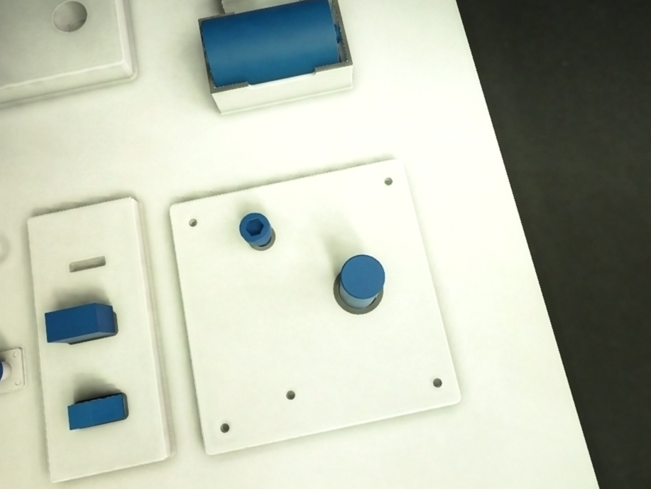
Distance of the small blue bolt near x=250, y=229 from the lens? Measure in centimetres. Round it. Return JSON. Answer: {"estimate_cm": 21}
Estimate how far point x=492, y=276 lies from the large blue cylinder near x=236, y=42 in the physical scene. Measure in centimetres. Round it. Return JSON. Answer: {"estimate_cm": 15}
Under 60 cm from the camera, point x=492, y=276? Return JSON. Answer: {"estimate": true}
